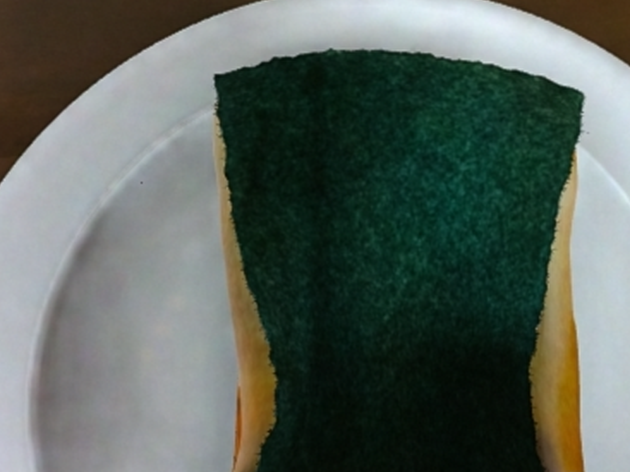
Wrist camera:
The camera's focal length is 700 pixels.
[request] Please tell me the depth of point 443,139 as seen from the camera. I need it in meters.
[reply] 0.093
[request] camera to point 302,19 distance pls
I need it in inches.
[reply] 6.1
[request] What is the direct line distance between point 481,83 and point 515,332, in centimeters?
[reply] 3.4
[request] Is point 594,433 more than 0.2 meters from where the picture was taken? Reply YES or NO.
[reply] NO
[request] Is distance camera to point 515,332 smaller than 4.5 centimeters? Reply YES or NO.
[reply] NO
